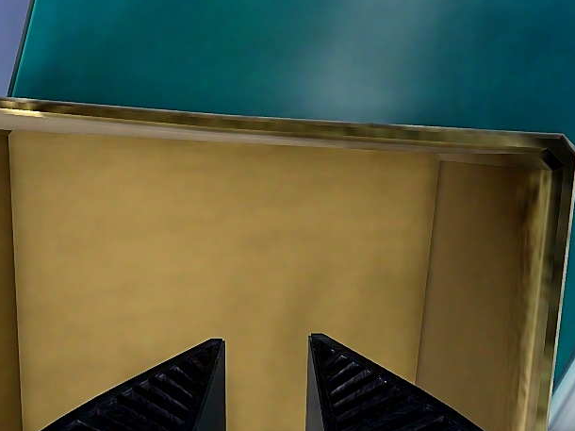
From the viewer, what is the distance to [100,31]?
264 millimetres

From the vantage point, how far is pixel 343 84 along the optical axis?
0.245 meters

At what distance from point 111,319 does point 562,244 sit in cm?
26.3

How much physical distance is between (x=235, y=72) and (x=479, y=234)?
16.5 centimetres

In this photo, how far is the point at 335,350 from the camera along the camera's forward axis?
91mm

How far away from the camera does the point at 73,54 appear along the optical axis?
0.269 m

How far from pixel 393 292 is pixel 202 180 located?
0.414 feet

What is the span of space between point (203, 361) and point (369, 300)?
0.178 meters

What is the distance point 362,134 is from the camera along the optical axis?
0.322ft

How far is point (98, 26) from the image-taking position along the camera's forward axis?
0.264 meters

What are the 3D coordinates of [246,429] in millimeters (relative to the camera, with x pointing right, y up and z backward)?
(-26, -133, -282)

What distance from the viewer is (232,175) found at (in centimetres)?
25.8

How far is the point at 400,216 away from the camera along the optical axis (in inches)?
9.66

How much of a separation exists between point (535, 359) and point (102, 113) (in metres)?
0.115

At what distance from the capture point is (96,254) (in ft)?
0.924

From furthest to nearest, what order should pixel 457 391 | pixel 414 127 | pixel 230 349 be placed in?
pixel 230 349
pixel 457 391
pixel 414 127

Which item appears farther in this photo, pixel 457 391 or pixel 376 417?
pixel 457 391

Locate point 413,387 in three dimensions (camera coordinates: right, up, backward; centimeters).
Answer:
(2.1, -2.9, -7.7)

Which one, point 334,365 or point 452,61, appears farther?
point 452,61

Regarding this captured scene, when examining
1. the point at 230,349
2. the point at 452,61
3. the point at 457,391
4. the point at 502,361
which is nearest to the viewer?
the point at 502,361

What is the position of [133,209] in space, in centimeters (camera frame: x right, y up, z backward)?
(-9.3, 0.3, -27.3)

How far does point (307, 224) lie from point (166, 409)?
0.187m
